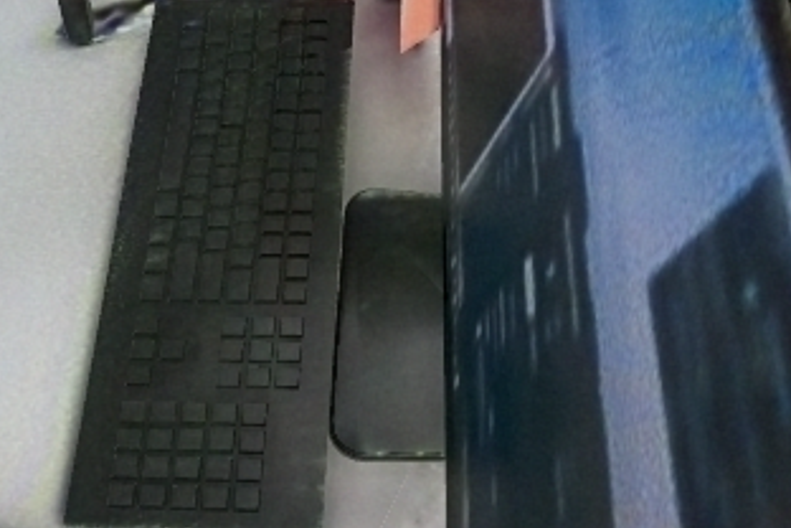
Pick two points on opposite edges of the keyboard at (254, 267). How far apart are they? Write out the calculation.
Physical size: about 15.6 cm
Opposite edges: (109, 259), (336, 273)
Apparent size = sqrt((336 - 109)^2 + (273 - 259)^2) = 227 px
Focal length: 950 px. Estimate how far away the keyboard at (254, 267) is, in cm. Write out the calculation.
Distance from the camera = focal length * physical size / apparent size = 950 * 15.6 / 227 = 65.3 cm
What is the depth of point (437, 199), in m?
0.710
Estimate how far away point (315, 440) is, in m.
0.599
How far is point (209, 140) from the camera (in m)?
0.699
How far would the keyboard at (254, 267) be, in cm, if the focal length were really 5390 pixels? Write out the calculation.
Distance from the camera = focal length * physical size / apparent size = 5390 * 15.6 / 227 = 370.4 cm
